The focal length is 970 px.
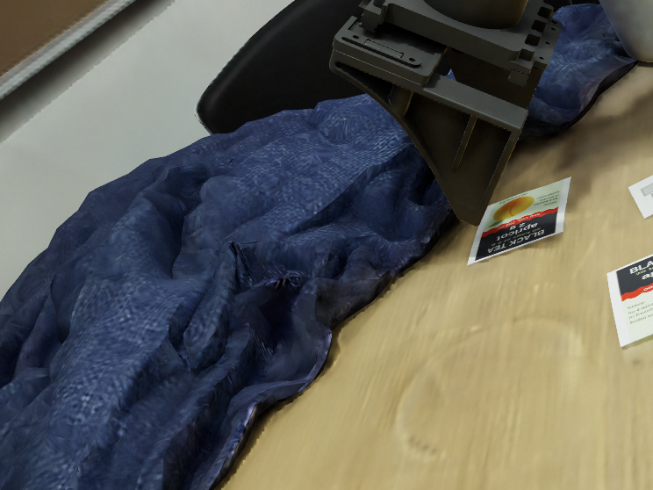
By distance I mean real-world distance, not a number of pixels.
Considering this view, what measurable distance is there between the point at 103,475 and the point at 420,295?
7.74 inches

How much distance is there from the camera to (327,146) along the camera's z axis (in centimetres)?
65.7

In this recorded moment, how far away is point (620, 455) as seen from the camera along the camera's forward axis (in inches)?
14.06

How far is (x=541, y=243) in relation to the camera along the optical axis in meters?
0.527

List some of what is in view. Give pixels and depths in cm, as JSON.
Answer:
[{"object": "tea packet", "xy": [545, 205], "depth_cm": 55.9}]

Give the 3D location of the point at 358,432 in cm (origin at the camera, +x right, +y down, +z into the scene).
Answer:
(1.5, 9.0, 46.6)

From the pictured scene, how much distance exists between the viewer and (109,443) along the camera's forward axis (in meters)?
0.483

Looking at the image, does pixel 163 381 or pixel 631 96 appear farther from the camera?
pixel 631 96

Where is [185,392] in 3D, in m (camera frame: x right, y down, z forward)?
(-0.073, 0.077, 0.510)

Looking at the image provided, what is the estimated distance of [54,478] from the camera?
18.95 inches

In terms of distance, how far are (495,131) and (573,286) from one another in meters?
0.087

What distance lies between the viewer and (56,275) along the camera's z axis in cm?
58.3

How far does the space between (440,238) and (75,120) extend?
704 mm

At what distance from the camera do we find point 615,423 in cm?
37.3

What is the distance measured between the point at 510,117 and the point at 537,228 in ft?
0.303

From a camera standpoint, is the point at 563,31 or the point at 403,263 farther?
the point at 563,31

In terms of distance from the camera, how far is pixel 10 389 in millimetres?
559

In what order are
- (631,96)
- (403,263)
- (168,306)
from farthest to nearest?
(631,96)
(403,263)
(168,306)
